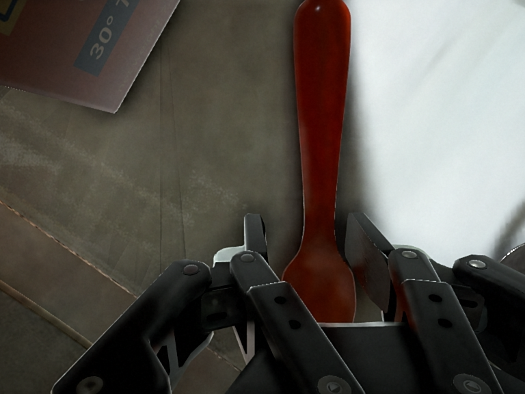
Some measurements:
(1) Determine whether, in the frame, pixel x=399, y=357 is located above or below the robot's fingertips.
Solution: below
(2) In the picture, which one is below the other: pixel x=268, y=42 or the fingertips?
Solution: the fingertips
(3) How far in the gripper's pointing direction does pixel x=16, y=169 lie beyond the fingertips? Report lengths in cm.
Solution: 1.5 cm
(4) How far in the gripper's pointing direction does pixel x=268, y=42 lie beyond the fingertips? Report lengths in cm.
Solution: 2.2 cm
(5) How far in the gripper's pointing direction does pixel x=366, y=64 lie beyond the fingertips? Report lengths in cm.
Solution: 1.8 cm
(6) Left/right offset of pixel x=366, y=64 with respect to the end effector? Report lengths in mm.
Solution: right by 25 mm
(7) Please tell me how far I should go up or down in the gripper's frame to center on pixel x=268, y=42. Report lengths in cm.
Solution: up by 7.9 cm
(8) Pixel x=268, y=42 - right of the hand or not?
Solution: no
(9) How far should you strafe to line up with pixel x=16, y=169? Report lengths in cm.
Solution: left by 13.3 cm
